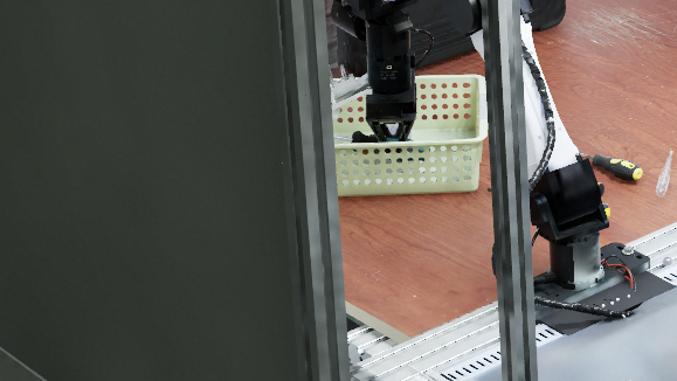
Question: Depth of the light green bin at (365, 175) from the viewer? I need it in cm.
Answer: 380

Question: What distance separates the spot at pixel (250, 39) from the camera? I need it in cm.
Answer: 289

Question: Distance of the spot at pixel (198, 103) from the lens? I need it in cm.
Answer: 302

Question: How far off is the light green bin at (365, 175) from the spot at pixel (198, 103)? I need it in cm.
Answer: 80

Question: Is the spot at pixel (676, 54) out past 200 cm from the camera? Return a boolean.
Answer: true

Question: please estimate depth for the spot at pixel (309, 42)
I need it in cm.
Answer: 277

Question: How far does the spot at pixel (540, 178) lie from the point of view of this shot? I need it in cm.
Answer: 349

